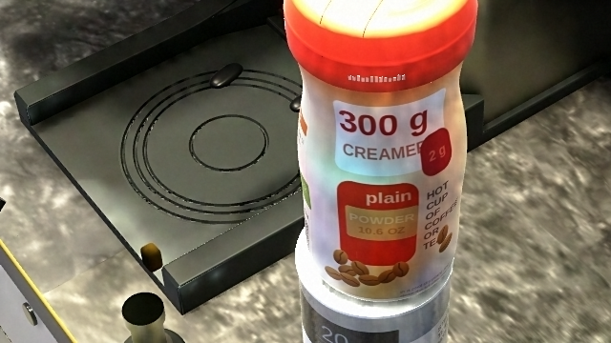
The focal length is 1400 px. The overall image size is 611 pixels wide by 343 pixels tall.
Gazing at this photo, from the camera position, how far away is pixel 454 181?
602 millimetres

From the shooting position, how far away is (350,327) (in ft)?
2.148

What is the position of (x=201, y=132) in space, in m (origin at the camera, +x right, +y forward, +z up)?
(-0.071, 0.965, 0.027)

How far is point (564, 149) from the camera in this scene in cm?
95.5

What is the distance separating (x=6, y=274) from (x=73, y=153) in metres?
0.120

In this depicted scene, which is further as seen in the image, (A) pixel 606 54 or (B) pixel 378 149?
(A) pixel 606 54

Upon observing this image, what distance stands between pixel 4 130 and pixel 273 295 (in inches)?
9.73

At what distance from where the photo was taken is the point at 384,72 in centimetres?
53.3

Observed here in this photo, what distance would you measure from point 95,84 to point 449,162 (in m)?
0.454

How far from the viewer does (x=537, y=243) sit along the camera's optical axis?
89.9 cm

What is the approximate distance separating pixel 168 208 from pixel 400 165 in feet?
1.202

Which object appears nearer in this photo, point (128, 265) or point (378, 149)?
point (378, 149)

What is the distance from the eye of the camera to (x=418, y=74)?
0.537m

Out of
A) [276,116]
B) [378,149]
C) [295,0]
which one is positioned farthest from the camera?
[276,116]

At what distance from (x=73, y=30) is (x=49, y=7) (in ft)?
0.119

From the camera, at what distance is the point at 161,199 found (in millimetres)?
924

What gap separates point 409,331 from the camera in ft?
2.162

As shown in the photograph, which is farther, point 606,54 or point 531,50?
point 606,54

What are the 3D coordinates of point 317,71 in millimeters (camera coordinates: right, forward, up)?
(5, 545, 39)

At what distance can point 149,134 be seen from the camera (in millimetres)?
966

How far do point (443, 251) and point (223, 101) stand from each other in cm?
38.1

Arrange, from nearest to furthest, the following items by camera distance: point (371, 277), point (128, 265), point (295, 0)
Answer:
point (295, 0)
point (371, 277)
point (128, 265)

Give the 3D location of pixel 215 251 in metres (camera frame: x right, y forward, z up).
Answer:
(-0.056, 0.868, -0.049)
